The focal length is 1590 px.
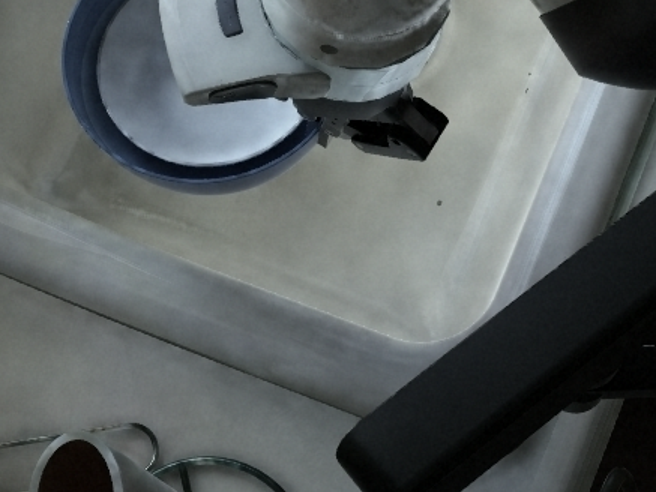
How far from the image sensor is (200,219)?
1204 millimetres

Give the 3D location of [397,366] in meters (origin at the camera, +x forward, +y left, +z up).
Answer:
(0.958, -0.042, -0.073)

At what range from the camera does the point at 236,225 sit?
3.937ft

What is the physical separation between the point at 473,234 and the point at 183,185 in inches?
13.44

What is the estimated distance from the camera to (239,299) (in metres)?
0.980

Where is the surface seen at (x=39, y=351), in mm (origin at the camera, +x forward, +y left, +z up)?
(997, 179, -66)

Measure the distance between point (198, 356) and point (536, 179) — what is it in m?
0.315

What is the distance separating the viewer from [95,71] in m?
0.965

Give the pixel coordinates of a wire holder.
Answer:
[186,482]

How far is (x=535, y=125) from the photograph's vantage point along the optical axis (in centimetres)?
119.9

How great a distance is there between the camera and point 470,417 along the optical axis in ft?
1.715

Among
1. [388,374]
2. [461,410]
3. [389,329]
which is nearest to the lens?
[461,410]

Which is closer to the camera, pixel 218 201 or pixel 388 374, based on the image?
pixel 388 374

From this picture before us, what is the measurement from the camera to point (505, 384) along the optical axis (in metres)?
0.526

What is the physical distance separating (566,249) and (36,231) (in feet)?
1.082

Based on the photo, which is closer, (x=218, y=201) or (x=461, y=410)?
(x=461, y=410)

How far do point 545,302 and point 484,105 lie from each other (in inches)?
27.28

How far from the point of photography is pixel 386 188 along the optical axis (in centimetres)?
120.1
